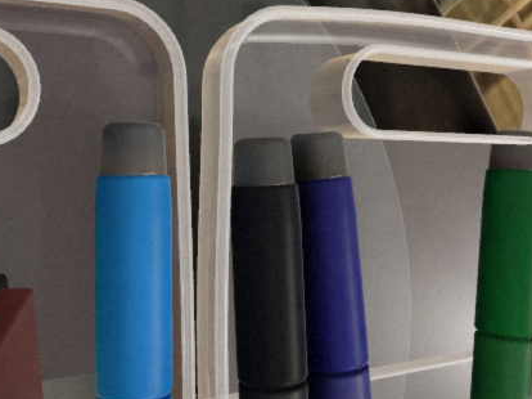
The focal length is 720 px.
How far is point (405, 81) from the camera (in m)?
0.160
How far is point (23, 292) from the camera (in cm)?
6.9
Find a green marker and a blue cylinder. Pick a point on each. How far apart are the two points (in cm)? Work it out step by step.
Green marker: at (499, 386), depth ~ 13.8 cm
Blue cylinder: at (133, 341), depth ~ 10.4 cm
Gap in the image plane ~ 6.8 cm
Depth gap = 13.8 - 10.4 = 3.4 cm
Straight-line distance = sqrt(gap in the image plane**2 + depth gap**2) = sqrt(6.8**2 + 3.4**2) = 7.6 cm
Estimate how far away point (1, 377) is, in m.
0.061
